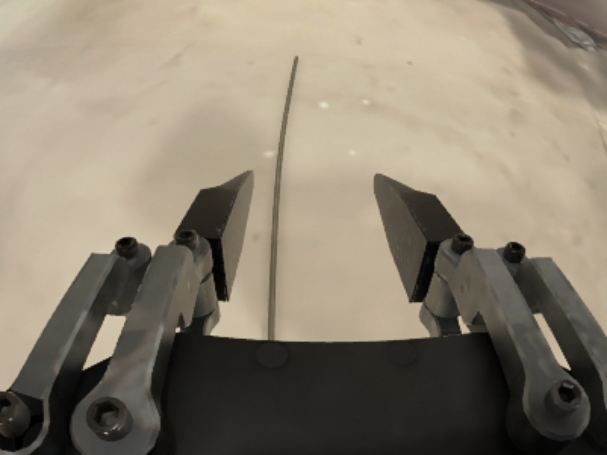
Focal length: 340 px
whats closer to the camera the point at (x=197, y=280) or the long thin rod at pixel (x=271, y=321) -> the point at (x=197, y=280)
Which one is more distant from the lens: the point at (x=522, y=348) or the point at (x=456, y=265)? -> the point at (x=456, y=265)
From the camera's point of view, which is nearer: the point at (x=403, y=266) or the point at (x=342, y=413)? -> the point at (x=342, y=413)
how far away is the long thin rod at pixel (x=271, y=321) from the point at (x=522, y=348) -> ~266 mm
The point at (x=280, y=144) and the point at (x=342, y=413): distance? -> ~353 mm
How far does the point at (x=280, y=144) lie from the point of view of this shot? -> ~371 mm
